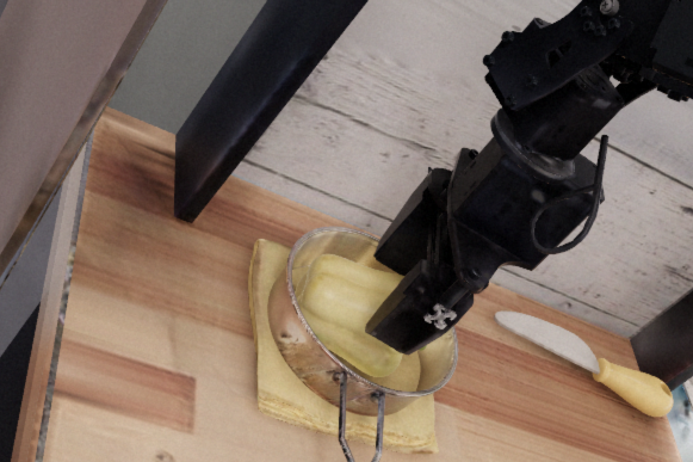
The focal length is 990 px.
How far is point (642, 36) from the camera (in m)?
0.35
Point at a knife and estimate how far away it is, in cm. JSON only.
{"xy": [649, 394], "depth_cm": 61.4}
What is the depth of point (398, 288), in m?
0.43
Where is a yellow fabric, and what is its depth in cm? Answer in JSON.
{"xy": [286, 401], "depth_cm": 45.0}
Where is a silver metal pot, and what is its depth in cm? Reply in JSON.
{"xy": [357, 401], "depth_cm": 46.0}
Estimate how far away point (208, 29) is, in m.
1.13
